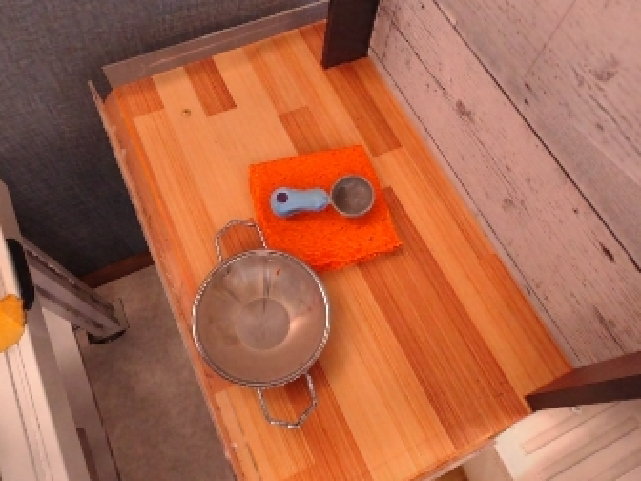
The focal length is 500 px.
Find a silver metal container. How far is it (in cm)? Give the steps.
Pixel: (254, 329)
Endpoints: (217, 374), (313, 271)
Apparent size = √((313 − 217)² + (374 − 271)²) = 141 px
Real size ≈ 9.6 cm
Distance from the camera = focal length × real size ÷ apparent size = 500 × 9.6 ÷ 141 = 34.0 cm
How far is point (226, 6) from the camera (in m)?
0.543
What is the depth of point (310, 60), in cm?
47.9
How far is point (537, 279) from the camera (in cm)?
36.1
